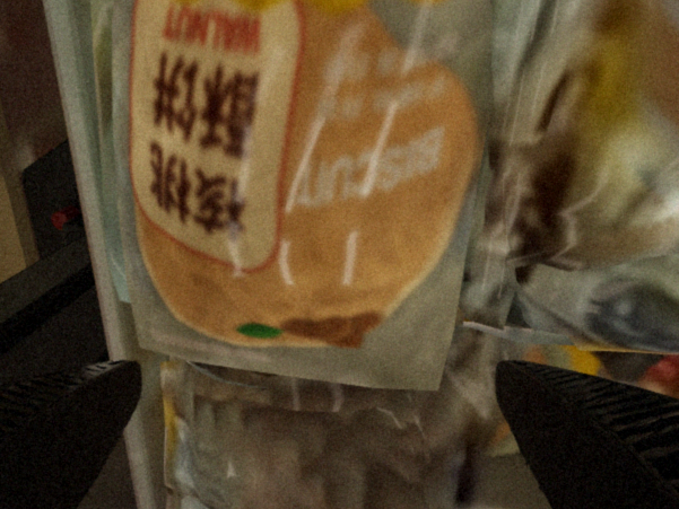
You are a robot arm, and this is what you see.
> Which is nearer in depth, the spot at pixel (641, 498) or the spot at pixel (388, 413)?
The spot at pixel (641, 498).
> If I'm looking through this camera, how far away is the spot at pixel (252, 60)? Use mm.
About 132 millimeters.
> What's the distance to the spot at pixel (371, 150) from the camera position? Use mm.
About 127 millimeters.
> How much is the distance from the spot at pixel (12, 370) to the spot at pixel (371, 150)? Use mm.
About 579 millimeters.
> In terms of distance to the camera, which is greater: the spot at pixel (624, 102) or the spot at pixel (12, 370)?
The spot at pixel (12, 370).
